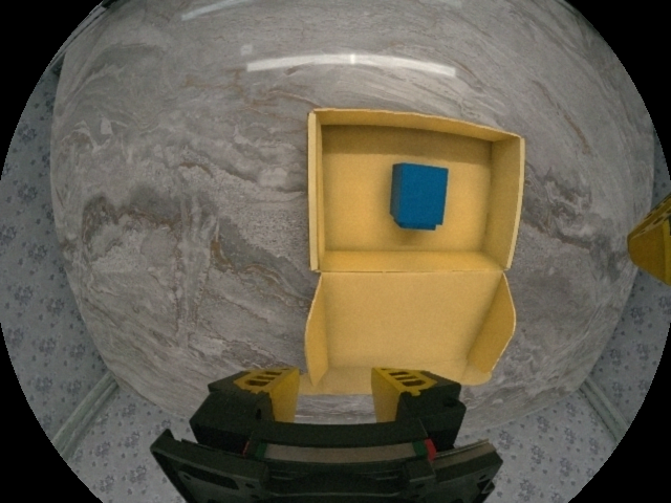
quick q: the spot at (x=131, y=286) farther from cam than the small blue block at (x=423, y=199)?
Yes.
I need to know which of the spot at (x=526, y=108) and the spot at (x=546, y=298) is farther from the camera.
The spot at (x=546, y=298).
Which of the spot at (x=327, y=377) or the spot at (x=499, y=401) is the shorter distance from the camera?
The spot at (x=327, y=377).
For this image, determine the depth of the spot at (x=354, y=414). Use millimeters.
266 millimetres.
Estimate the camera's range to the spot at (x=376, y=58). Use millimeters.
139 millimetres.
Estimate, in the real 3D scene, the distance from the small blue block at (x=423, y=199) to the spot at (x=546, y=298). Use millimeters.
227 millimetres.
